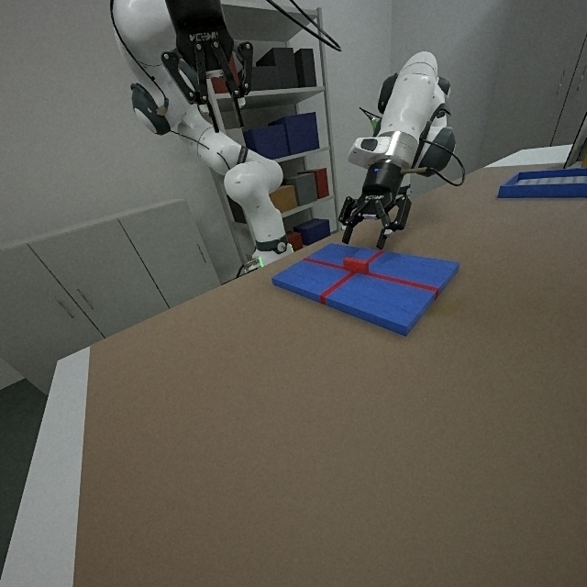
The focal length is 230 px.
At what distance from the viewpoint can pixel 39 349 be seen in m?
1.29

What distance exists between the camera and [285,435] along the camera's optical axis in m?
0.27

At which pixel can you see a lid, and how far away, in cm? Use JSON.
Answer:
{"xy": [378, 296], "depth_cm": 42.1}

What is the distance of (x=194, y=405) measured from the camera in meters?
0.32

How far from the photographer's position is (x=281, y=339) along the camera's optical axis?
15.91 inches

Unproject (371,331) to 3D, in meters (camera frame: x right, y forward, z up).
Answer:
(0.127, 0.379, -0.062)

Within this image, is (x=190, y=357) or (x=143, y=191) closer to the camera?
(x=190, y=357)

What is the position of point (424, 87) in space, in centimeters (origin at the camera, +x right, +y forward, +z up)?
(24.7, 43.8, 38.9)

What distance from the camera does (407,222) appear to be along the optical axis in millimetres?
771

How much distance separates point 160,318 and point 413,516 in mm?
558

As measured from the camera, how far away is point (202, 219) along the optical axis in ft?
6.63

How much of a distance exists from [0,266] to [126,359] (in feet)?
4.26

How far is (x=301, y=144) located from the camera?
6.500ft

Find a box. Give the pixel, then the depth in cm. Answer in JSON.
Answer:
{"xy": [580, 188], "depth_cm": 66.0}

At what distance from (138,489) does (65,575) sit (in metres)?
0.07

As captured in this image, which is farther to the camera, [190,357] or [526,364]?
[190,357]

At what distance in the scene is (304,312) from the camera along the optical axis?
0.46m

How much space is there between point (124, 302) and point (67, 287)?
272mm

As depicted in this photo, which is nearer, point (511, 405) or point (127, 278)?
point (511, 405)
